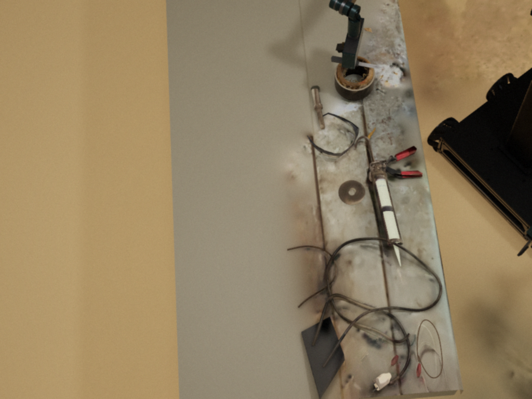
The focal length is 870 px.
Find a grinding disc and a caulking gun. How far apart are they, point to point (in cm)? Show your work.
Grinding disc: at (359, 187), depth ≈ 298.1 cm
Caulking gun: at (387, 212), depth ≈ 288.6 cm
Difference across the image ≈ 11.6 cm
Depth difference = 298.1 - 288.6 = 9.5 cm
Total distance = √(difference across the image² + depth difference²) = √(11.6² + 9.5²) = 15.0 cm
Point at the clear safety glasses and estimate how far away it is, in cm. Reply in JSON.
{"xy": [352, 126], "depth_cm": 303.2}
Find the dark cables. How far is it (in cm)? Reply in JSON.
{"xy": [338, 249], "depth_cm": 288.2}
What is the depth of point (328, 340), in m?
2.740
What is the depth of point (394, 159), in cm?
298.4
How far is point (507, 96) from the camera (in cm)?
372.8
